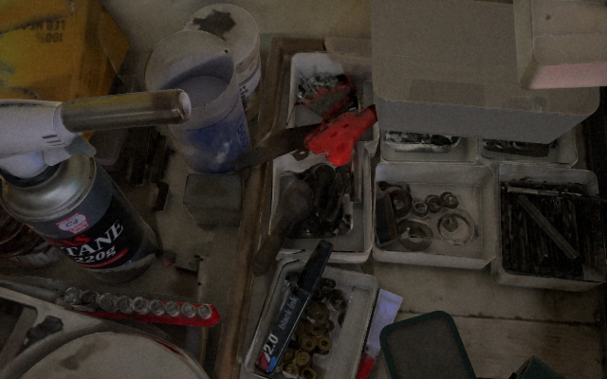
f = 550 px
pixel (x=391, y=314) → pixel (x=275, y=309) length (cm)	10.6
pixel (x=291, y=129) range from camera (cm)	53.8
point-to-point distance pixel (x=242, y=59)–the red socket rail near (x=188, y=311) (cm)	23.1
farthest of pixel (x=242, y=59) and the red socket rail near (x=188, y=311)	pixel (x=242, y=59)
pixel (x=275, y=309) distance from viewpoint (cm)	50.9
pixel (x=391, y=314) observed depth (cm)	50.0
